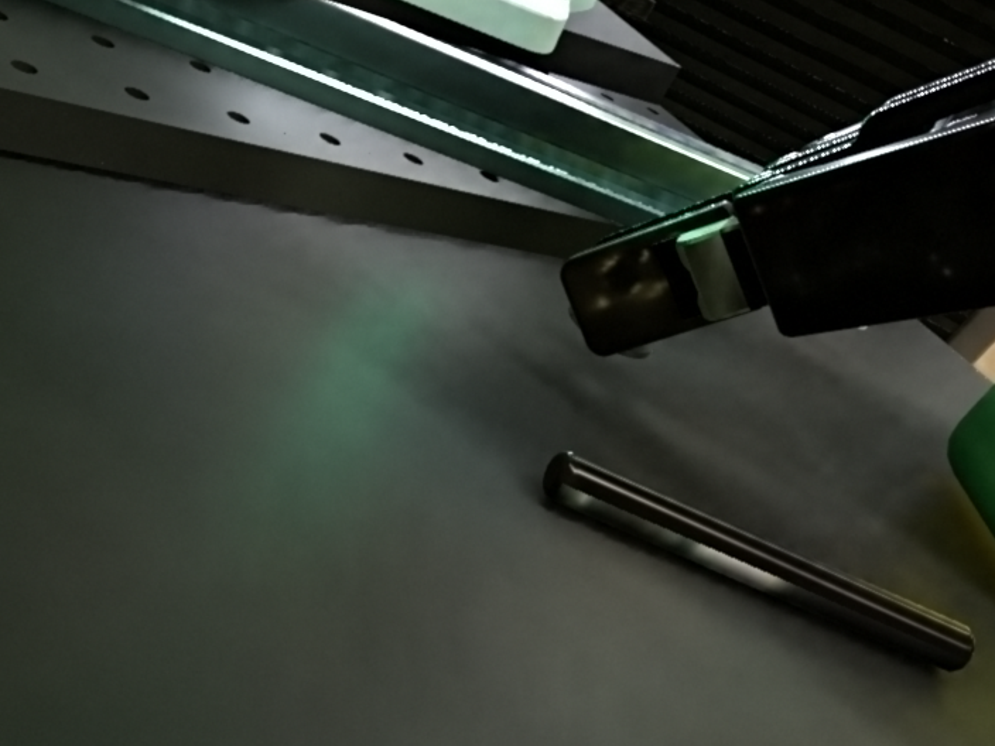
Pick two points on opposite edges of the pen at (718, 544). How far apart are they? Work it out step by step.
Physical span ≈ 9.0 cm
Endpoints: (545, 469), (972, 656)
Apparent span = √((972 − 545)² + (656 − 469)²) = 466 px
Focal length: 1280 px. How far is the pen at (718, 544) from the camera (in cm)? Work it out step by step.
Depth = focal length × physical span / apparent span = 1280 × 9.0 / 466 = 24.7 cm
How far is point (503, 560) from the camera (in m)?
0.21
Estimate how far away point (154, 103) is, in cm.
27.4
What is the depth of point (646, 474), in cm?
26.4
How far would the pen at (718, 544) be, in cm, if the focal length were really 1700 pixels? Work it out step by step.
Depth = focal length × physical span / apparent span = 1700 × 9.0 / 466 = 32.8 cm
